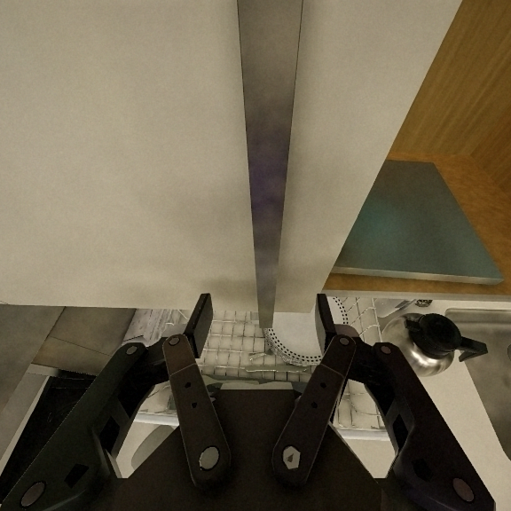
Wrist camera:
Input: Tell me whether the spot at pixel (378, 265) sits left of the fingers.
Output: No
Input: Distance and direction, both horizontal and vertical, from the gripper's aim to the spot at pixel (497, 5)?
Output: Right: 28.0 cm, up: 25.0 cm
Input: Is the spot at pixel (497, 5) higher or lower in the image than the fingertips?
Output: Higher
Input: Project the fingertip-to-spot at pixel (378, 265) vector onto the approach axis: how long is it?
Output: About 8.4 cm
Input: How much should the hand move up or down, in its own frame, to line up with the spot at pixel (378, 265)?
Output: Down: 2.3 cm
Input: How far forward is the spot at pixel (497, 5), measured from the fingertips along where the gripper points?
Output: About 24.6 cm
